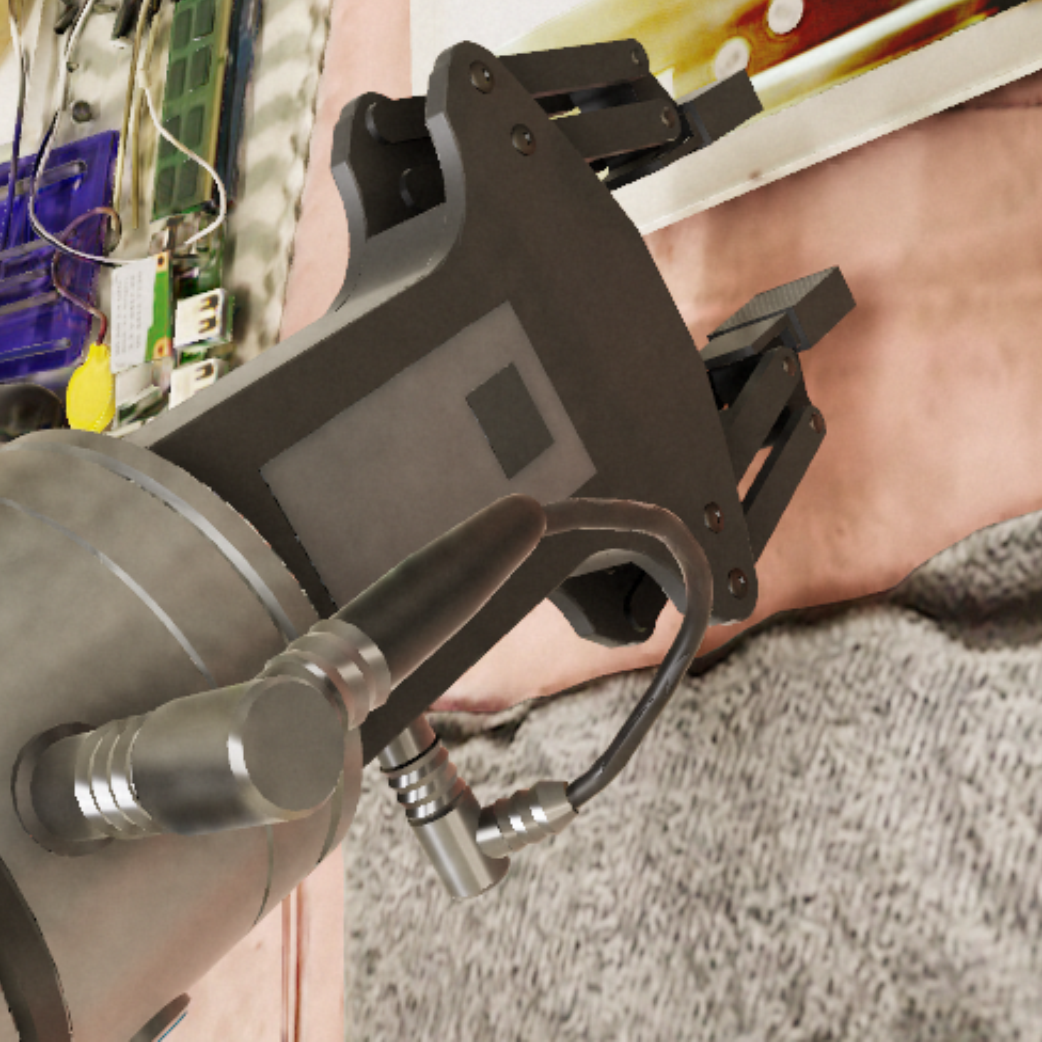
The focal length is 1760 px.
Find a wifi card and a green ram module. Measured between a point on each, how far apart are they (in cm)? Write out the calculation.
Wifi card: at (144, 312), depth ≈ 45.6 cm
Green ram module: at (201, 45), depth ≈ 47.9 cm
Difference across the image ≈ 7.5 cm
Depth difference = 47.9 - 45.6 = 2.3 cm
Distance = sqrt(difference across the image^2 + depth difference^2) = sqrt(7.5^2 + 2.3^2) = 7.8 cm
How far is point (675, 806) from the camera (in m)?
0.317
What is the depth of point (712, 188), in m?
0.341
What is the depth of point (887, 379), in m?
0.317
